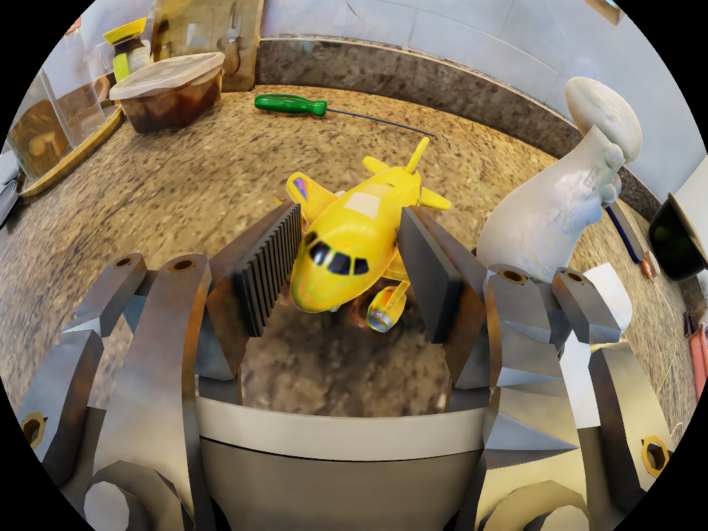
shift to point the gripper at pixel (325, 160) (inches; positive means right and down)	(-1, -1)
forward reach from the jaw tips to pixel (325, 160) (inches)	5
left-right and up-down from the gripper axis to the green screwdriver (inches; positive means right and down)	(-2, -3)
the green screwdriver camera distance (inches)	9
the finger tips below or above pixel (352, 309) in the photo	above
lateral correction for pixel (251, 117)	left
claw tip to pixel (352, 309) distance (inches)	2
